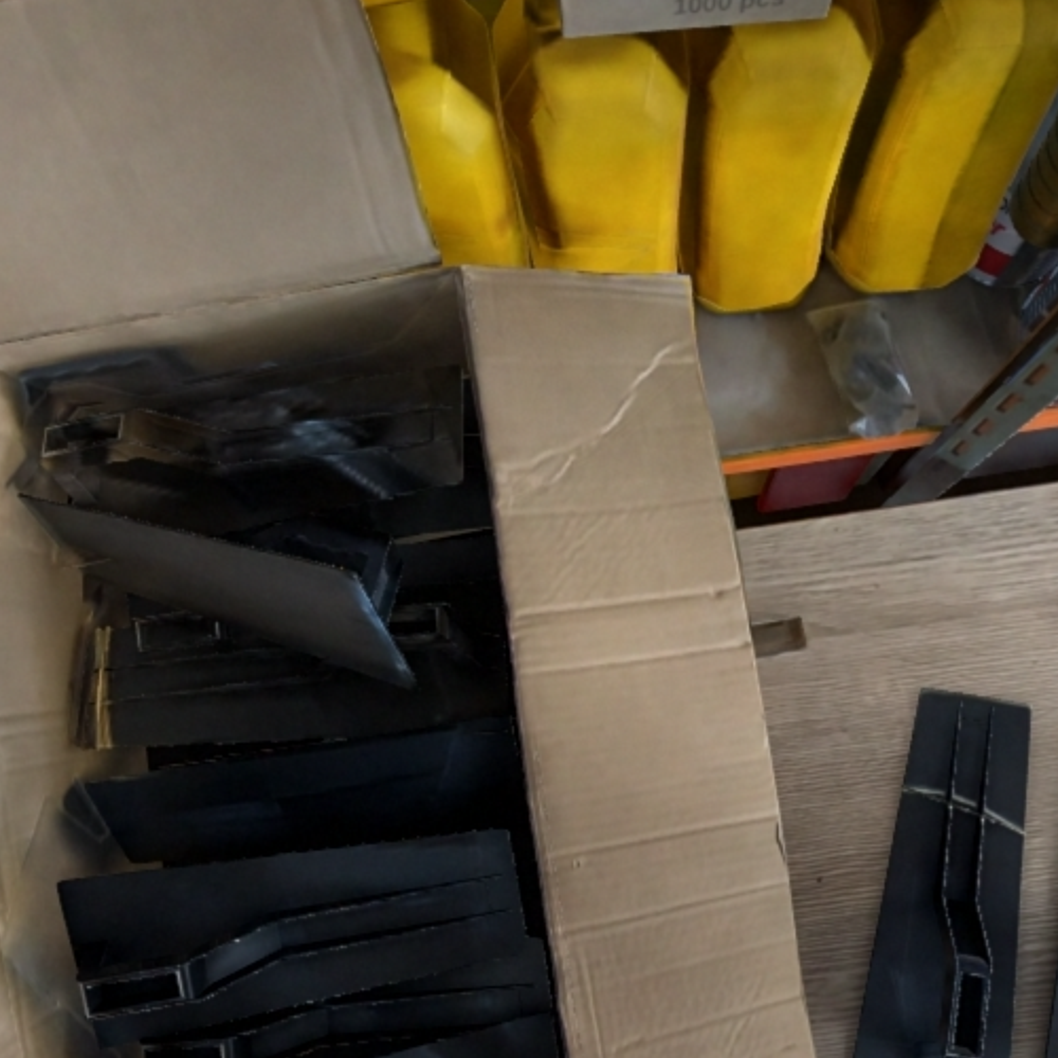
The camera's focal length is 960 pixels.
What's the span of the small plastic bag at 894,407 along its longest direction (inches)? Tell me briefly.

Best guess, 4.6 inches.

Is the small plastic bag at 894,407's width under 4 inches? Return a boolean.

True

